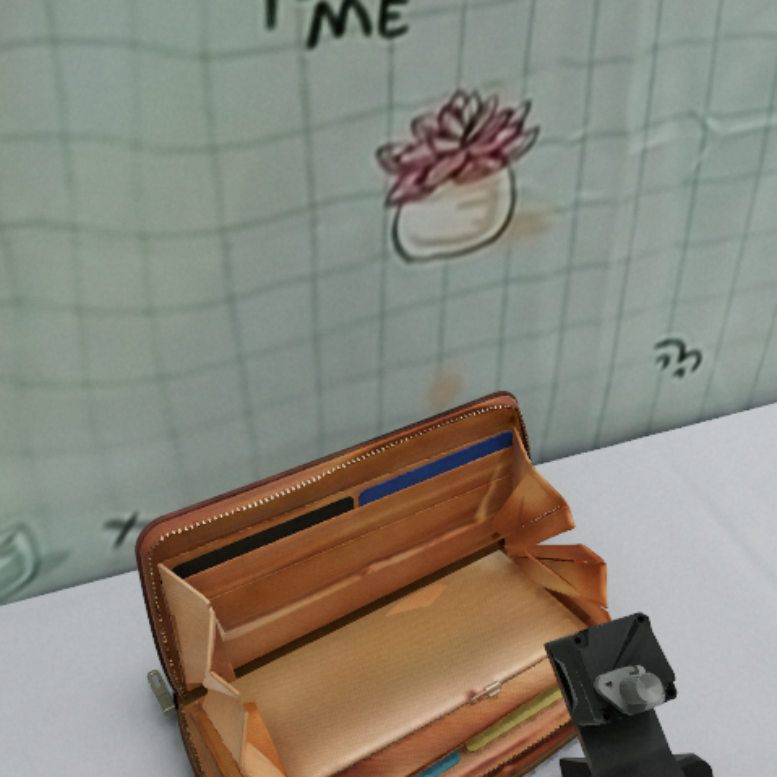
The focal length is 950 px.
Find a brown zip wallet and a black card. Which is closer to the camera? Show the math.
Brown zip wallet: at (347, 630), depth ~ 44.7 cm
Black card: at (200, 565), depth ~ 39.2 cm
Compare the depths: 39.2 < 44.7
Closer: black card
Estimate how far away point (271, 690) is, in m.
0.42
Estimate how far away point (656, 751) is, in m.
0.28
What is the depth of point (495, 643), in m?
0.43
